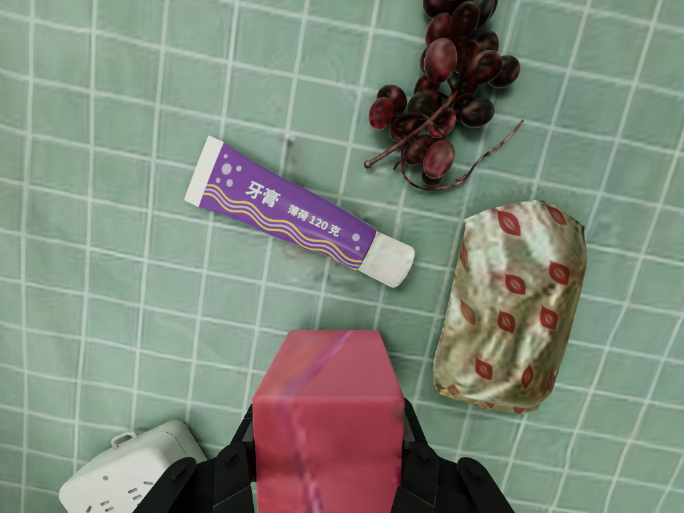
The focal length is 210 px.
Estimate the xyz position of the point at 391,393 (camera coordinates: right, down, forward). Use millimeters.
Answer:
(23, 65, 99)

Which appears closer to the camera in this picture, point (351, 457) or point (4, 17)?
point (351, 457)

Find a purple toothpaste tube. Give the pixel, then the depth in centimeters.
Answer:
(336, 230), 13.7 centimeters

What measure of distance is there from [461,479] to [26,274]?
32.4 centimetres

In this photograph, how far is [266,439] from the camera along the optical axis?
0.099 m

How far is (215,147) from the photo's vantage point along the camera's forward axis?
0.501ft

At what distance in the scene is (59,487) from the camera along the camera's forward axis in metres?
0.195

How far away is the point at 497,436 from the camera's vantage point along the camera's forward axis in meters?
0.186

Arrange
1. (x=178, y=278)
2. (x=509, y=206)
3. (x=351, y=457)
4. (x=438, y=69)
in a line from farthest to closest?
(x=178, y=278) → (x=509, y=206) → (x=438, y=69) → (x=351, y=457)

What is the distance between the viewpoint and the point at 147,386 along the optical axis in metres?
0.183

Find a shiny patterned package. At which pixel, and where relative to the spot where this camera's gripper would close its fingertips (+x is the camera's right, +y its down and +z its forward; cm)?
[507,357], offset (12.0, -2.5, 0.6)

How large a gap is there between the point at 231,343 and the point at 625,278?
0.326 meters

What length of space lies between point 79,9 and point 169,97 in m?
0.082

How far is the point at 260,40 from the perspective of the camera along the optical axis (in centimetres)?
15.2

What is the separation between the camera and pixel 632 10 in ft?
0.484

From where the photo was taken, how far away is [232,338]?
0.178m

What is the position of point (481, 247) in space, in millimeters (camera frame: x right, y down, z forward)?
(96, -6, 144)

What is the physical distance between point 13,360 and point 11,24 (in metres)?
0.264
